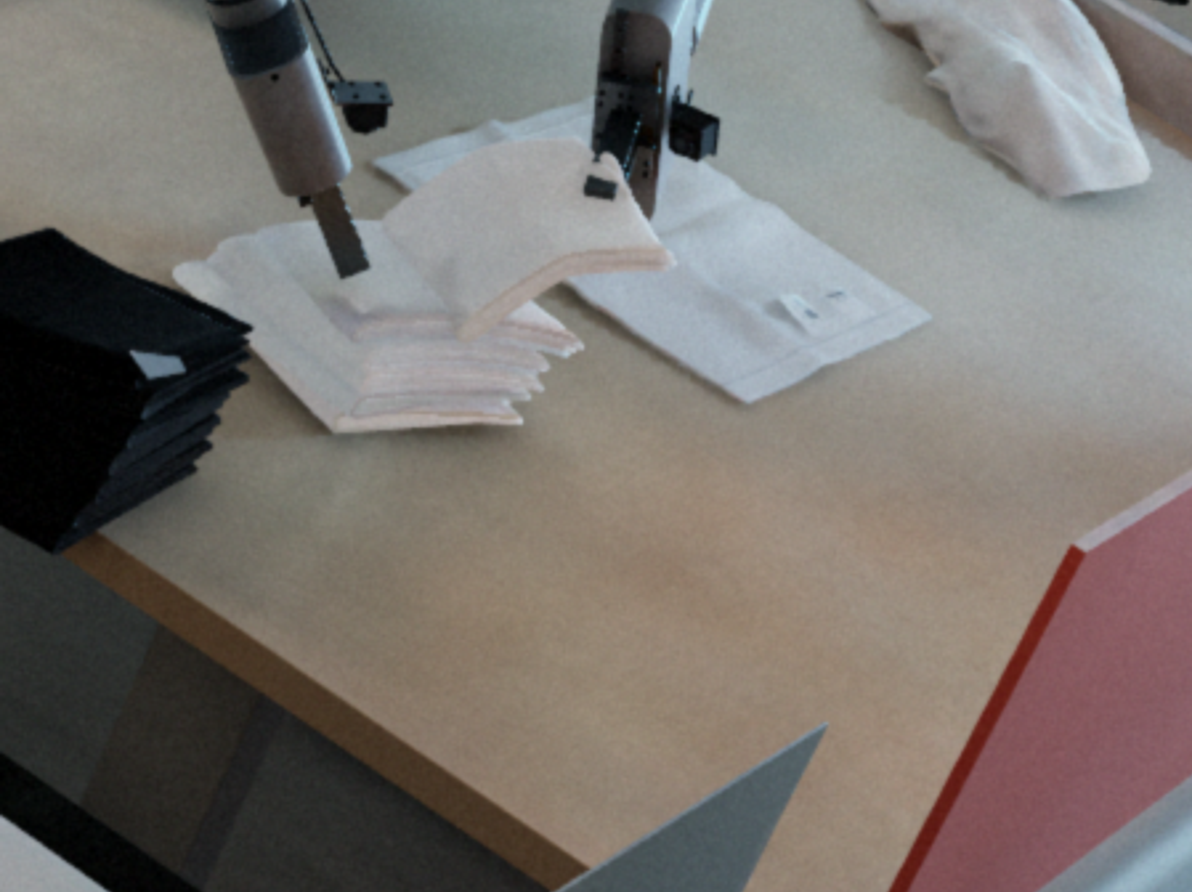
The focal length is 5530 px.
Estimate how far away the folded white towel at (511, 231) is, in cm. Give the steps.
Actual size ~ 14.1 cm
Opposite edges: (412, 267), (628, 189)
Size in the image = sqrt((628 - 412)**2 + (267 - 189)**2) = 230 px
Distance = focal length * actual size / size in the image = 5530 * 14.1 / 230 = 339.0 cm
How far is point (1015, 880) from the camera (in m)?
2.93
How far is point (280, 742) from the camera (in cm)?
448.4
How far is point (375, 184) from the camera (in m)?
3.63
